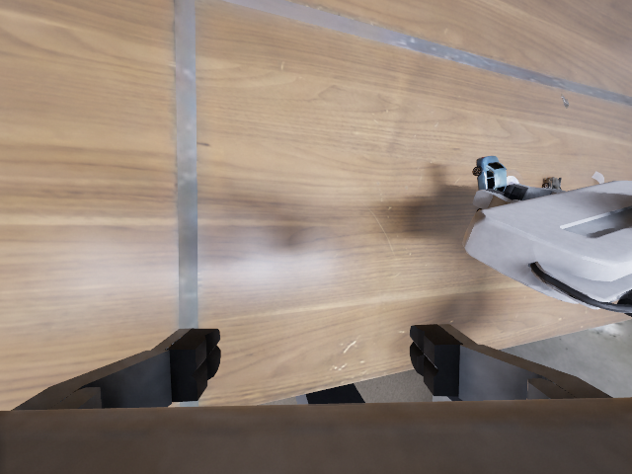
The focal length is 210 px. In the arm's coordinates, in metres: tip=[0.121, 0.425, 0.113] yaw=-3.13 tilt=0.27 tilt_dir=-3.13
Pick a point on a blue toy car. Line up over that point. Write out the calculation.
Blue toy car: pixel (498, 179)
Going straight down, the gripper lands at: (277, 267)
Offset right in the image ≈ 0.225 m
Offset up in the image ≈ 0.094 m
Image right, in the arm's axes = (cos(yaw), sin(yaw)) = (cos(-3.13), sin(-3.13)) = (-1.000, -0.012)
Image up, in the arm's axes = (-sin(yaw), cos(yaw)) = (0.012, -1.000)
Move = offset right · image right + offset up · image up = 0.225 · (-1.000, -0.012) + 0.094 · (0.012, -1.000) = (-0.224, -0.097) m
New position = tip + move = (0.121, 0.425) + (-0.224, -0.097) = (-0.103, 0.328) m
Distance to move = √((-0.224)² + (-0.097)²) = 0.244 m
Lined up to begin with (within 0.02 m)? 0.244 ≥ 0.02, so no
